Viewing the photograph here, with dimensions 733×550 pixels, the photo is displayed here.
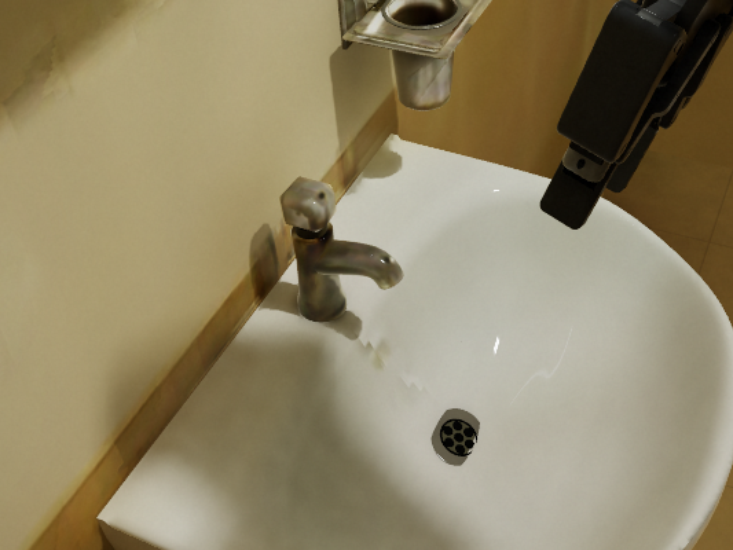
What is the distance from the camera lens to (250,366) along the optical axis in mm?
770

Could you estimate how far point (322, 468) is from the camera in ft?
2.449

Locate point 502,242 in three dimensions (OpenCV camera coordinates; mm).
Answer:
(133, -32, 927)

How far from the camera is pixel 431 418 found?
0.860 meters

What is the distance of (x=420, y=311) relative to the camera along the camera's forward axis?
87.6cm

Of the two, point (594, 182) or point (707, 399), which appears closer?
point (594, 182)

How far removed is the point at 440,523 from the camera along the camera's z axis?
78.9 cm

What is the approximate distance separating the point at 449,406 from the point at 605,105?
542 millimetres

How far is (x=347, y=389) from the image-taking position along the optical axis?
79.0 cm

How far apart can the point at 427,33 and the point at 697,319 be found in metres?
0.337

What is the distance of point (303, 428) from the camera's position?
0.740 meters

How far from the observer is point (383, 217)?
35.16 inches

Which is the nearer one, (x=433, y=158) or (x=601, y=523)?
(x=601, y=523)

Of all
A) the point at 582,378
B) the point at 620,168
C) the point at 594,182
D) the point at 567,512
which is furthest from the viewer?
the point at 582,378

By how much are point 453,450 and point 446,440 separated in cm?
1.0

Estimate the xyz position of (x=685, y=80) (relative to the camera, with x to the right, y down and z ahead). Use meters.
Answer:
(0.131, -0.080, 0.387)

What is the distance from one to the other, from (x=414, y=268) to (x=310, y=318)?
12.4cm
